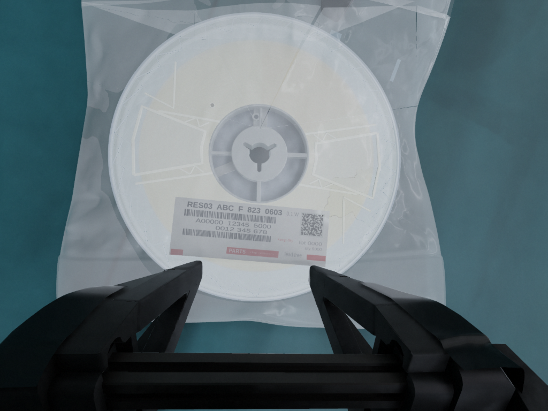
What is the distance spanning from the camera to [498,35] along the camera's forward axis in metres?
0.20

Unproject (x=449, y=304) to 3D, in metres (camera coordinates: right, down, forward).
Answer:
(0.118, 0.066, 0.186)

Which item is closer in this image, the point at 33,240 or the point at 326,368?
the point at 326,368

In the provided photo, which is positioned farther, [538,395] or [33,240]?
[33,240]

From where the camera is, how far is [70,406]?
0.224ft

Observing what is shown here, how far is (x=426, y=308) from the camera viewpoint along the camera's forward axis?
3.61 inches

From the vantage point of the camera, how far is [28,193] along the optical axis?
0.563ft

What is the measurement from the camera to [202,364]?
7.9 cm

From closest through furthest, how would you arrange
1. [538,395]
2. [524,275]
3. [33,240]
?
[538,395]
[33,240]
[524,275]

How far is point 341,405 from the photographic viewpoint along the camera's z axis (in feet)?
0.26

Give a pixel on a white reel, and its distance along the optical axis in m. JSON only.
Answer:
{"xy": [350, 197], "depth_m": 0.173}

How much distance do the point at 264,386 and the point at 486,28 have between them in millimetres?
265

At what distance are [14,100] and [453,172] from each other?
0.29 m

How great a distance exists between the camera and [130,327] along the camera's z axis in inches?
3.28

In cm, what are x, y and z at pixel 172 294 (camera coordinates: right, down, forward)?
(-4.3, 3.7, 11.6)

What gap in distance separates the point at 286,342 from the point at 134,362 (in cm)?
11.9

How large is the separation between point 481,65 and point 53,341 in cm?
27.4

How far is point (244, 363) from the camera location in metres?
0.08
